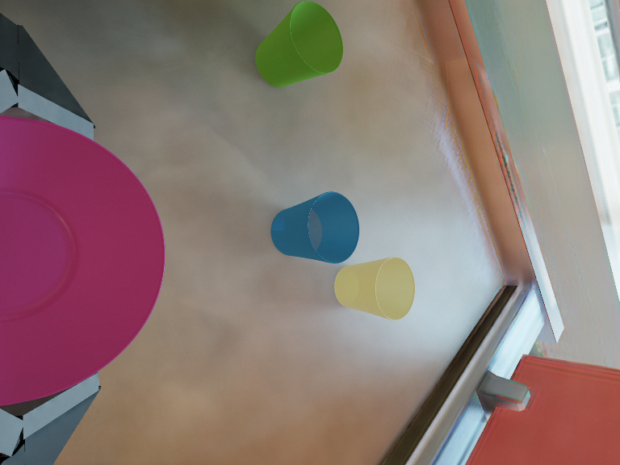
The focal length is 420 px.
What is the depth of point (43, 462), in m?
0.114
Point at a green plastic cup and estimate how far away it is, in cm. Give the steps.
Location: (308, 41)
Endpoints: (271, 85), (333, 18)
Apparent size = sqrt((333 - 271)^2 + (85 - 18)^2) = 91 px
Real size ≈ 10.3 cm
Depth = focal length * real size / apparent size = 420 * 10.3 / 91 = 47.5 cm
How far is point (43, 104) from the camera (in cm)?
11.9
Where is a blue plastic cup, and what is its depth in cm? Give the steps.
Location: (316, 230)
Endpoints: (275, 217), (359, 232)
Apparent size = sqrt((359 - 275)^2 + (232 - 217)^2) = 85 px
Real size ≈ 10.0 cm
Depth = focal length * real size / apparent size = 420 * 10.0 / 85 = 49.4 cm
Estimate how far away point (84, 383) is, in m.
0.134
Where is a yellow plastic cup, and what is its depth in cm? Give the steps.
Location: (362, 291)
Endpoints: (334, 288), (414, 288)
Apparent size = 414 - 334 = 80 px
Real size ≈ 10.5 cm
Depth = focal length * real size / apparent size = 420 * 10.5 / 80 = 55.1 cm
